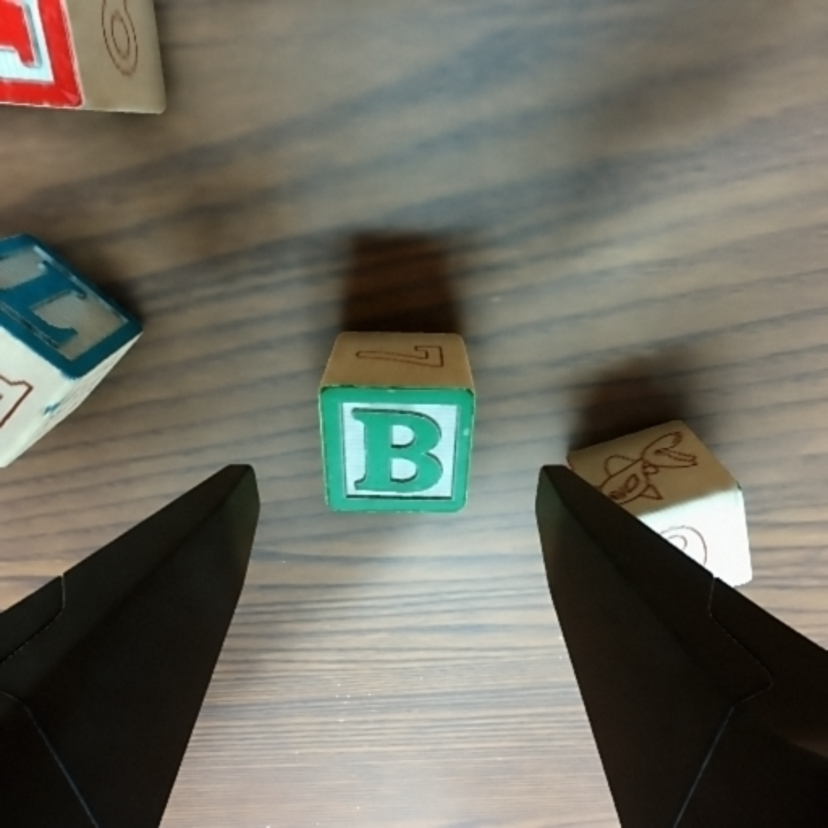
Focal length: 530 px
how much do we shift the wrist sideways to center the fingers on the block @ <384, 435>
(Unit: centimeters)
left 0.3 cm
Compute the x-y correction (tool frame, no approach) needed to point the gripper at point <464, 827>.
Options: right 2.6 cm, up 21.7 cm | left 2.6 cm, up 21.7 cm | left 2.6 cm, down 21.7 cm | right 2.6 cm, down 21.7 cm
right 2.6 cm, down 21.7 cm
The block @ <384, 435>: how far in front of the fingers, along the direction the hand points, in centimeters?
1.0 cm
How far left/right must the TCP travel to sit in line with point <620, 390>?
Options: right 5.5 cm | left 5.5 cm
right 5.5 cm
